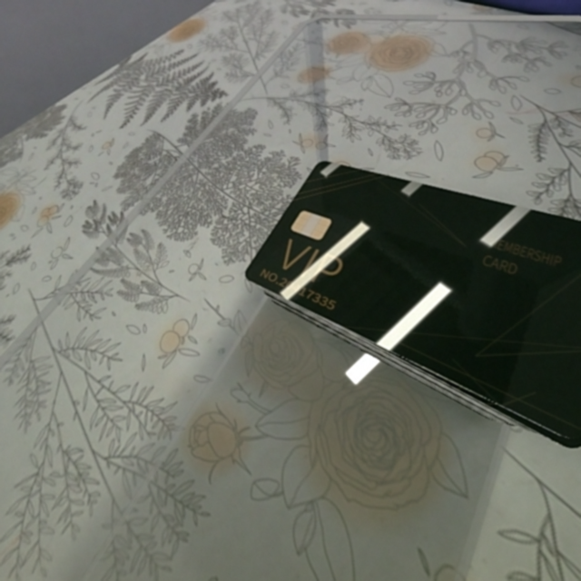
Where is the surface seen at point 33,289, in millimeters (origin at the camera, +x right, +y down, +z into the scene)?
(-148, -1, 135)

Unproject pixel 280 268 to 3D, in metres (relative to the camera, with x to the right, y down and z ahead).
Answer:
(-0.003, -0.007, 0.074)

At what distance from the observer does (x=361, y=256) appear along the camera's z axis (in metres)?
0.070

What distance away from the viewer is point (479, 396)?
5.3 centimetres

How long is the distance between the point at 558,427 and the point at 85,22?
1.401 feet

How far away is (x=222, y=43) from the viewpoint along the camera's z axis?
0.207 metres

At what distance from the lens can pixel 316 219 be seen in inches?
3.07

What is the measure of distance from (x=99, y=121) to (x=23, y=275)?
0.144 m

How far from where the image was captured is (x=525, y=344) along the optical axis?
0.054 meters

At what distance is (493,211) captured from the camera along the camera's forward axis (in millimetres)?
67

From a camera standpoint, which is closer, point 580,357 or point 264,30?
point 580,357

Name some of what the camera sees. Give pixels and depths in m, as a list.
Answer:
- black card (428, 252): 0.066 m

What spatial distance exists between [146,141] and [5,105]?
203mm

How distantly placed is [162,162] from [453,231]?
0.176 metres

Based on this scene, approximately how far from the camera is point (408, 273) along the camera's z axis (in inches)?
2.56

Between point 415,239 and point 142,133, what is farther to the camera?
point 142,133

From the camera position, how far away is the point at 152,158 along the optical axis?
0.531 ft

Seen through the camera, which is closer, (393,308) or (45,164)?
(393,308)
